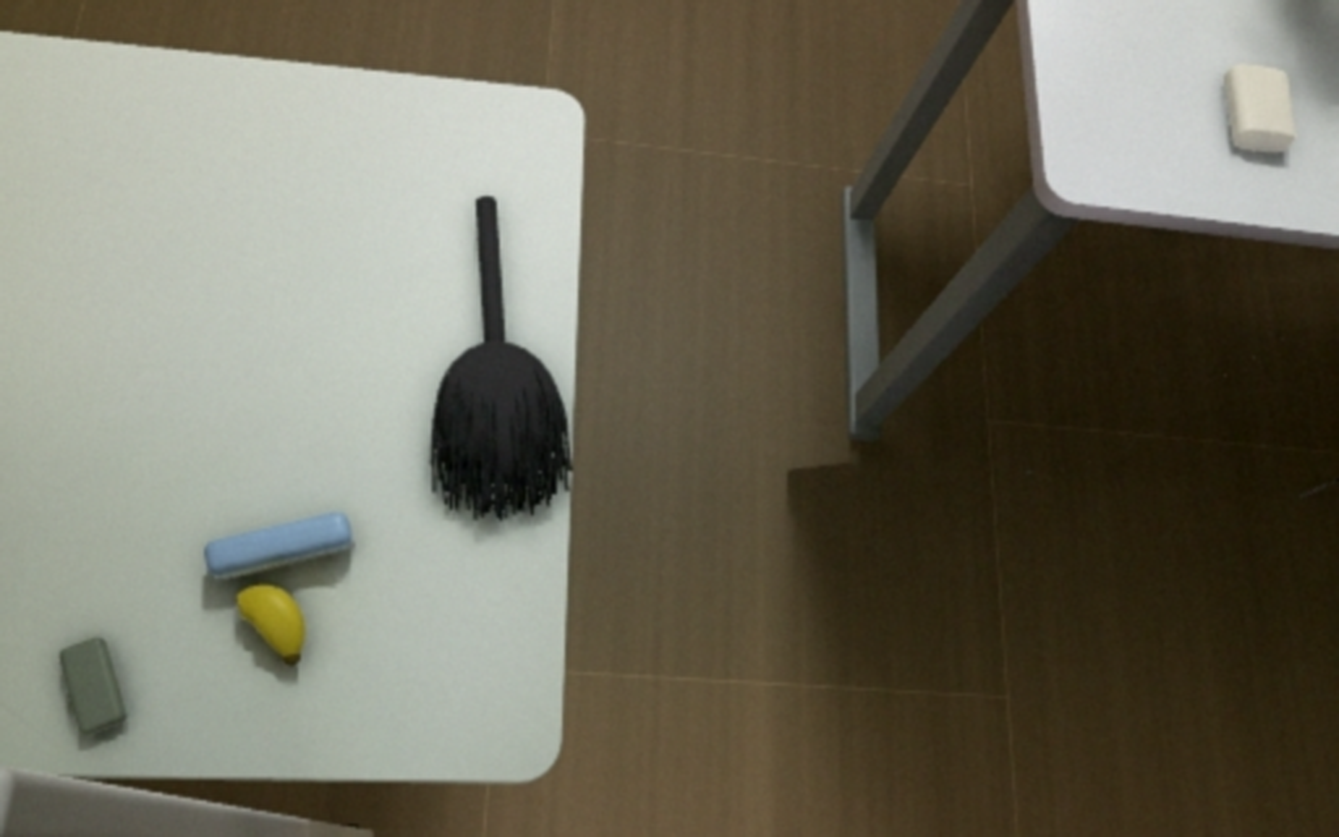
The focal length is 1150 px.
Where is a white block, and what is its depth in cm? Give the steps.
Location: (1269, 126)
Edge pixels: (1254, 65), (1265, 151)
Apparent span = √((1265 − 1254)² + (151 − 65)²) = 87 px
Physical span ≈ 8.9 cm
Distance from the camera = focal length × physical span / apparent span = 1150 × 8.9 / 87 = 117.6 cm
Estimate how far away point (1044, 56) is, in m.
1.150
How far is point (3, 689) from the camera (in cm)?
79.8
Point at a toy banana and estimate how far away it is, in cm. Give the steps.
Location: (278, 623)
Edge pixels: (249, 588), (303, 645)
Apparent span = √((303 − 249)² + (645 − 588)²) = 79 px
Physical span ≈ 5.6 cm
Distance from the camera = focal length × physical span / apparent span = 1150 × 5.6 / 79 = 81.5 cm
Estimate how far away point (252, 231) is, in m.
0.946
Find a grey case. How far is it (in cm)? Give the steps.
Location: (95, 683)
Edge pixels: (80, 643), (104, 729)
Apparent span = √((104 − 80)² + (729 − 643)²) = 89 px
Physical span ≈ 6.2 cm
Distance from the camera = focal length × physical span / apparent span = 1150 × 6.2 / 89 = 80.1 cm
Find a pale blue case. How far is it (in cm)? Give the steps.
Location: (278, 545)
Edge pixels: (207, 562), (350, 528)
Apparent span = √((350 − 207)² + (562 − 528)²) = 147 px
Physical span ≈ 10.1 cm
Distance from the camera = focal length × physical span / apparent span = 1150 × 10.1 / 147 = 79.0 cm
